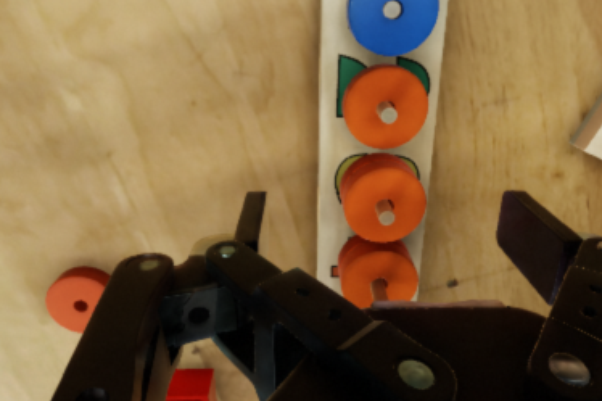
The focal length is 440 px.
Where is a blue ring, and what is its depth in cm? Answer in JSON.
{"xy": [364, 29], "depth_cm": 17.8}
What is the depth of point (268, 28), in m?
0.20
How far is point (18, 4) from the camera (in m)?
0.19
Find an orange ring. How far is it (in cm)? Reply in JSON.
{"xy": [409, 113], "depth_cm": 19.0}
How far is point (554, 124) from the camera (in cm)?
21.8
